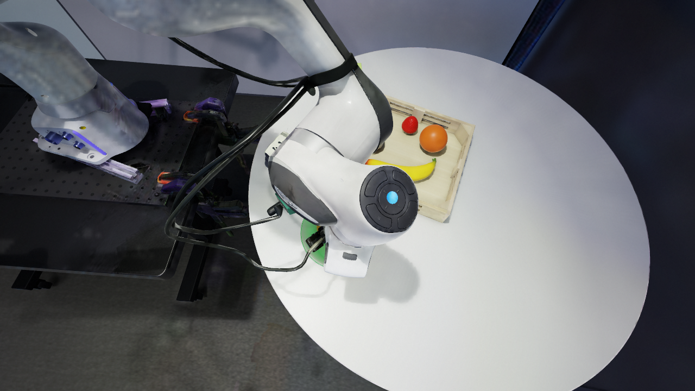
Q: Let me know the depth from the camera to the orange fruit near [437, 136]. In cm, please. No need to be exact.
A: 71 centimeters
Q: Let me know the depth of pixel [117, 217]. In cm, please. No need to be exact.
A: 62 centimeters
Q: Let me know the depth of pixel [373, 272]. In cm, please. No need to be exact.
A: 62 centimeters
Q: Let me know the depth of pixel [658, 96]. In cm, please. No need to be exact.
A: 84 centimeters
